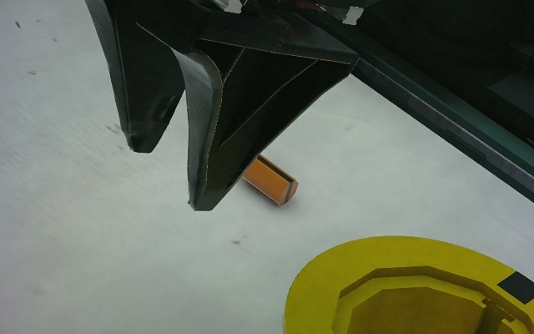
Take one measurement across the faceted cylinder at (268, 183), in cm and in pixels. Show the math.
Real size ≈ 1.3 cm
Endpoints: (262, 192), (280, 168)
Size in the image = √((280 - 262)² + (192 - 168)²) = 30 px
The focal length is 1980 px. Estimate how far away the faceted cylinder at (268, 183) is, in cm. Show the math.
Distance from the camera = focal length · real size / size in the image = 1980 · 1.3 / 30 = 85.8 cm
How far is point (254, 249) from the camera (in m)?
0.861
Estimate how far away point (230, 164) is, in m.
0.702
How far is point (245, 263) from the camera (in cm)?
85.2
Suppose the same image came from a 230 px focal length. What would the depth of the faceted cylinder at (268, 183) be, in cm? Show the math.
Distance from the camera = focal length · real size / size in the image = 230 · 1.3 / 30 = 10.0 cm
